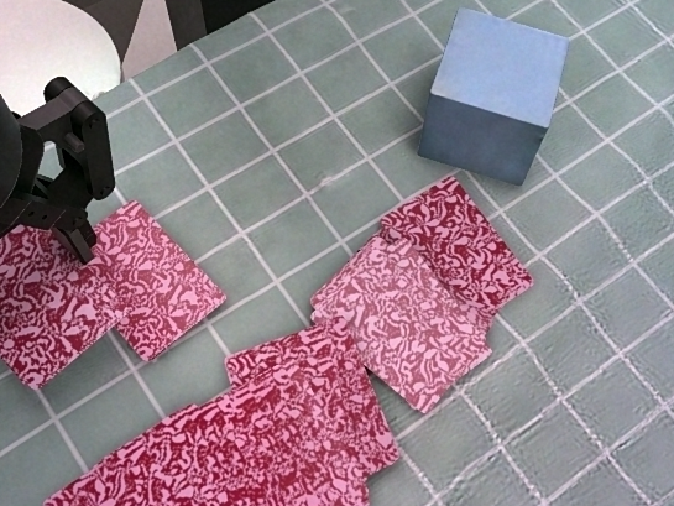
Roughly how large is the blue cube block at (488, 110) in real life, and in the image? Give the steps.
Real span ≈ 9.4 cm
Edge pixels: (471, 171), (515, 22)
Span in the image = √((515 − 471)² + (171 − 22)²) = 155 px
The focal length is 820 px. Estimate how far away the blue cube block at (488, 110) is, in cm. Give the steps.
Depth = focal length × real span ÷ span in the image = 820 × 9.4 ÷ 155 = 49.7 cm
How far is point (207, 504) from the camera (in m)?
0.424
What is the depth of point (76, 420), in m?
0.441
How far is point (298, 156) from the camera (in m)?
0.519
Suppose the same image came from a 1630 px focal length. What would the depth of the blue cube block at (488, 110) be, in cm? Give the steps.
Depth = focal length × real span ÷ span in the image = 1630 × 9.4 ÷ 155 = 98.9 cm
